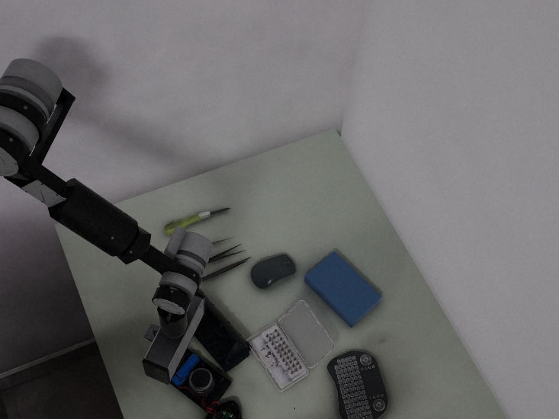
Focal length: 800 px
Distance from camera to the white bit case near (304, 328): does it exceed 3 ft? Yep.
Distance from camera to the spot at pixel (83, 107): does it exceed 8 ft? Nope.
Distance from camera to the dark grey mouse near (274, 274): does it exceed 4 ft? Yep.
Distance from camera to the black mini keyboard near (362, 404): does it exceed 4 ft? Yep.
